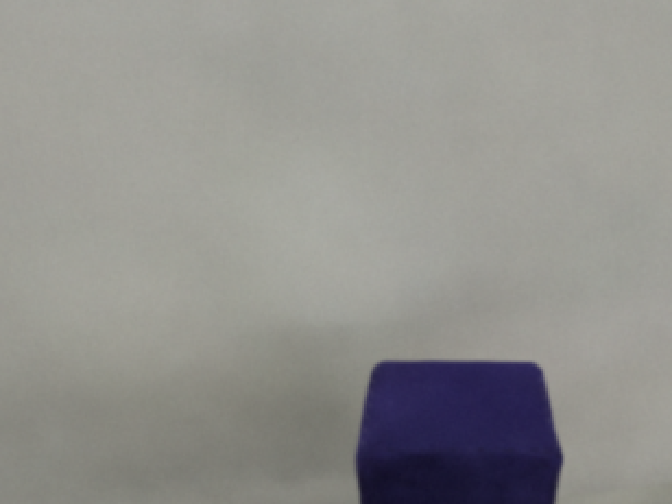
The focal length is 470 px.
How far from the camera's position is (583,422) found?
33.7cm

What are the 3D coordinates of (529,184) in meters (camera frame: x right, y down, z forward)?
(0.092, -0.031, 0.202)

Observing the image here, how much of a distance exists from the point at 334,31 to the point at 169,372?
223 millimetres

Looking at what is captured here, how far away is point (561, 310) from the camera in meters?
0.26

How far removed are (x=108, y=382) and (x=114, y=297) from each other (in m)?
0.07

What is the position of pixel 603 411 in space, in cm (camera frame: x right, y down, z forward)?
(20.1, 11.9, 32.6)

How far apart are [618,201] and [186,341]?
0.24 meters

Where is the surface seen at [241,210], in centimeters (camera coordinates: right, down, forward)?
(-3.8, -2.0, 22.8)

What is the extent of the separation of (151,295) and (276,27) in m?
0.15

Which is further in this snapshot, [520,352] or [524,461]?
[520,352]

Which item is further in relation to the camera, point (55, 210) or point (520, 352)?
point (520, 352)

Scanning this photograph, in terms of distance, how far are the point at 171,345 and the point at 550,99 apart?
238mm

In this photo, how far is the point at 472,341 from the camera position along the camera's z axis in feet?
0.92

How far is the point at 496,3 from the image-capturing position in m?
0.15

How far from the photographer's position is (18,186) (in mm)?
229

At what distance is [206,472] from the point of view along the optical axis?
1.284ft

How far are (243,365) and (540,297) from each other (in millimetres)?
177

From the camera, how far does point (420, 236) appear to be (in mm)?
229

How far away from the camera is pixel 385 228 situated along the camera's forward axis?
227mm

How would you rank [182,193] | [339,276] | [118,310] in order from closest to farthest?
[182,193] → [339,276] → [118,310]

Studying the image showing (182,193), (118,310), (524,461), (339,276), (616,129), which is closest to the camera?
(524,461)

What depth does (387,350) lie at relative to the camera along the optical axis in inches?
11.39

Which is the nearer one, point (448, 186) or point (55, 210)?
point (448, 186)
